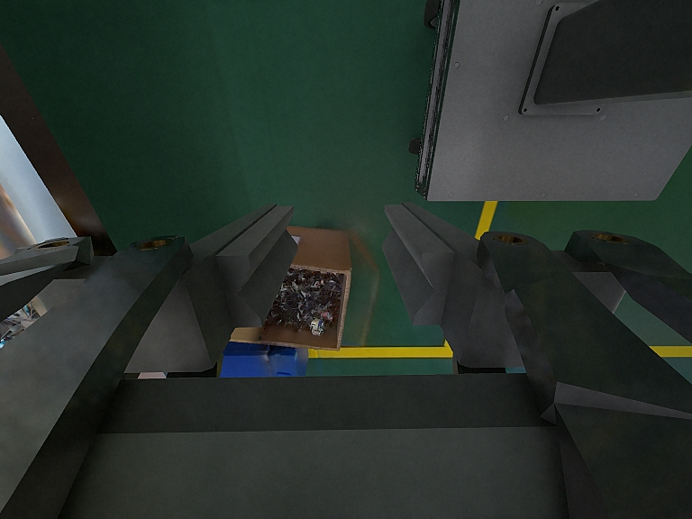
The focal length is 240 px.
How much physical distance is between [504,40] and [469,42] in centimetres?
6.7

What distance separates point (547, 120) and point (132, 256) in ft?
2.515

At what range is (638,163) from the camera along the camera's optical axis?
1.916ft

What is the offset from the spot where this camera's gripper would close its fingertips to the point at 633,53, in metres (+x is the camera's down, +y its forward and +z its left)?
(-0.271, 0.220, -0.402)

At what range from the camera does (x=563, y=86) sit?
0.437m

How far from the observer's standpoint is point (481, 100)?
0.520 metres

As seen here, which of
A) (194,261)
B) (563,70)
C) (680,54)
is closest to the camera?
(194,261)

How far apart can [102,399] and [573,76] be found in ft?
2.191

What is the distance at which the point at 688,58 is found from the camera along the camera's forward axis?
10.93 inches

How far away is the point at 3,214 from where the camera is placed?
289 millimetres

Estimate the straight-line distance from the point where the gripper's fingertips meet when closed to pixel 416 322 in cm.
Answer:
6.1

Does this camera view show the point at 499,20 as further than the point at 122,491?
Yes

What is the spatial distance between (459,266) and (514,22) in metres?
0.679

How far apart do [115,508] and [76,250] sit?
4.9 cm

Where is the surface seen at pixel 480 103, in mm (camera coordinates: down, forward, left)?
(-343, 522, -295)

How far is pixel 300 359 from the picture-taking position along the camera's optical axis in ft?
4.192

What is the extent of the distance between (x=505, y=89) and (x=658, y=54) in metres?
0.236

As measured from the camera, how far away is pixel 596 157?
0.577m

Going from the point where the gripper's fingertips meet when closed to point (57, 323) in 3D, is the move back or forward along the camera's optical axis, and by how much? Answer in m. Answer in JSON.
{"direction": "back", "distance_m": 0.086}

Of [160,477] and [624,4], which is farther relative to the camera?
[624,4]

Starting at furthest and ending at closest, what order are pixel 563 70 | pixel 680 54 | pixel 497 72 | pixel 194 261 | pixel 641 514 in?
1. pixel 497 72
2. pixel 563 70
3. pixel 680 54
4. pixel 194 261
5. pixel 641 514

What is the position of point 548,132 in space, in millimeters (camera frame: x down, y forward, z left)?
(-294, 550, -467)

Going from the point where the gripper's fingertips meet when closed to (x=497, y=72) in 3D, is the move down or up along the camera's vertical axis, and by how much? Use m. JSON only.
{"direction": "up", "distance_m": 0.374}

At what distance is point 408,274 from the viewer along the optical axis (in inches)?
2.99

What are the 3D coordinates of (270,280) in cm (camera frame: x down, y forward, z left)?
(0.7, 7.6, 2.4)

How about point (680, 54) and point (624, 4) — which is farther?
point (624, 4)

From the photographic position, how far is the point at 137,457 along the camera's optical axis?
0.057 ft
